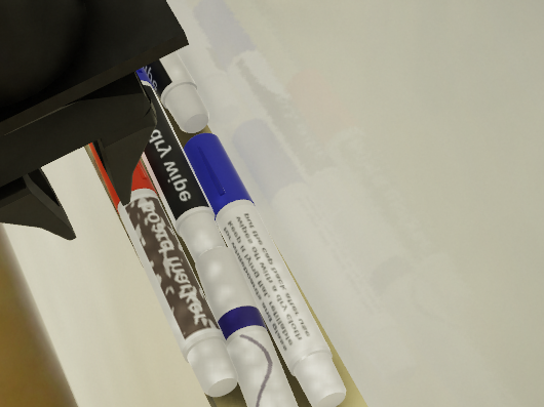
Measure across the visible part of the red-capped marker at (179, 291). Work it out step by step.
True span ~ 1.7 cm
Endpoints: (159, 301), (198, 283)
Apparent span = sqrt((198 - 159)**2 + (301 - 283)**2) = 43 px
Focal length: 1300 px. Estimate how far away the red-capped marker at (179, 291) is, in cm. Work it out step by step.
Depth = focal length * true span / apparent span = 1300 * 1.7 / 43 = 51.4 cm
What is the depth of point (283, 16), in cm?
46.6
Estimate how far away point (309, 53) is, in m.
0.45
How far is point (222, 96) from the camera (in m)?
0.56
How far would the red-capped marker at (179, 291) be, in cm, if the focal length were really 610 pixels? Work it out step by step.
Depth = focal length * true span / apparent span = 610 * 1.7 / 43 = 24.1 cm
